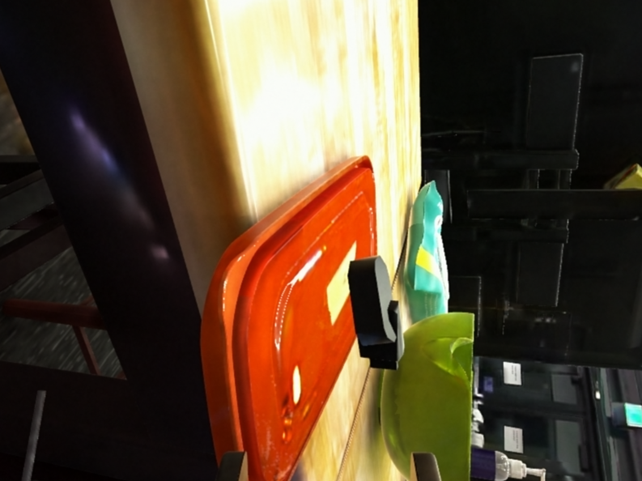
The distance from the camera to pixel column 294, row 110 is 0.234 meters.
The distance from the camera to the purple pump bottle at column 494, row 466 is 0.821 meters.
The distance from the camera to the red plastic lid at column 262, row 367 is 0.176 meters.
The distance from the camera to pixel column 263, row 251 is 0.185 meters.
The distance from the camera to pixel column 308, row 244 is 0.217 meters.
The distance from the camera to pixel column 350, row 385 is 0.375 meters.
